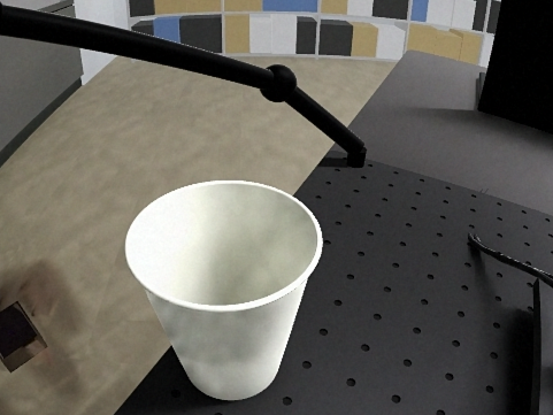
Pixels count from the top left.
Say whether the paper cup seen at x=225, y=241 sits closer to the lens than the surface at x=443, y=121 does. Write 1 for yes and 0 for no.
1
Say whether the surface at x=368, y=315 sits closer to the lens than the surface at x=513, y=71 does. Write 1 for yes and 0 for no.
1
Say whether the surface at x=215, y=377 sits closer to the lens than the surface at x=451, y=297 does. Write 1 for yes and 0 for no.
1
